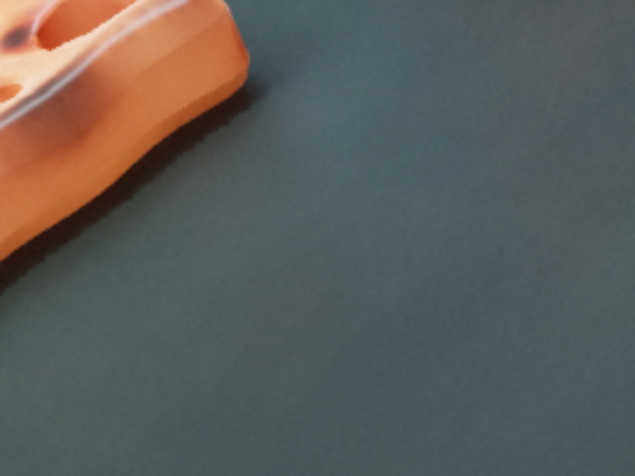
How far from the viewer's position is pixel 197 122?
92.2 cm

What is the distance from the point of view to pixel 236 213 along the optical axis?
85.5 cm

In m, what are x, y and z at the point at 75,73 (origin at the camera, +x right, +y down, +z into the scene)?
(-0.056, -0.038, 0.897)

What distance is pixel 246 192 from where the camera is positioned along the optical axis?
0.865 meters

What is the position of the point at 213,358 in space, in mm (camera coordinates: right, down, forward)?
(-21, 24, 785)

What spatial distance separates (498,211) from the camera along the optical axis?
2.608 ft

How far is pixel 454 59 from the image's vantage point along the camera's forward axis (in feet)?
2.917

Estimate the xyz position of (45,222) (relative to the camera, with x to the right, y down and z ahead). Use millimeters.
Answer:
(-62, -3, 889)

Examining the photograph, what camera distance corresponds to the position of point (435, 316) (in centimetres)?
75.9

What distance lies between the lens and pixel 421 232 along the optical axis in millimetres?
802

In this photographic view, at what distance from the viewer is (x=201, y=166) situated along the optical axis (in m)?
0.892

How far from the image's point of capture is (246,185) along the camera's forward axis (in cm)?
86.9
